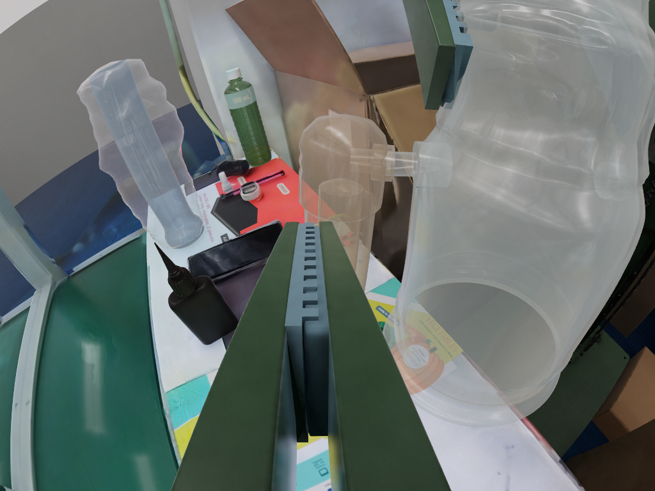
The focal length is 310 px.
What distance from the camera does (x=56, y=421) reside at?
29.0 cm

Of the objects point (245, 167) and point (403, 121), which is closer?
point (403, 121)

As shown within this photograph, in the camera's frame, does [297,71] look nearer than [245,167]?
Yes

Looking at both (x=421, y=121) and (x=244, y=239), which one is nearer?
(x=421, y=121)

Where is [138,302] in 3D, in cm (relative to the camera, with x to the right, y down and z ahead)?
(-32.8, 9.9, 45.4)

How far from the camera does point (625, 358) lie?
59.2 centimetres

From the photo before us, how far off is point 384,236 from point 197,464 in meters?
0.54

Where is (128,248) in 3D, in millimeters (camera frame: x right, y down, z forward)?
(-439, 6, 575)

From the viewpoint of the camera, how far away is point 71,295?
497 mm

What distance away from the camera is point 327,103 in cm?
48.3

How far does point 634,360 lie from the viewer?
69.2 cm

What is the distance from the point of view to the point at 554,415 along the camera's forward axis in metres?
0.57

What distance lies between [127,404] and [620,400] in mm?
1324

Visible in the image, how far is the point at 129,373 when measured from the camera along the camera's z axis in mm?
354

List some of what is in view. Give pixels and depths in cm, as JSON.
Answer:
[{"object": "green bottle", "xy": [250, 115], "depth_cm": 58.6}, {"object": "black pouch", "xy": [231, 166], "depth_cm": 64.1}, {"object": "black squeeze bottle", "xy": [201, 307], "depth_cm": 31.7}]

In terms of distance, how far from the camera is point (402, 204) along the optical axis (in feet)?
1.71

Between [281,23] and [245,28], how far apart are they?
19.5 centimetres

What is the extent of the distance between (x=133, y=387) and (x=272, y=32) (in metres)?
0.60
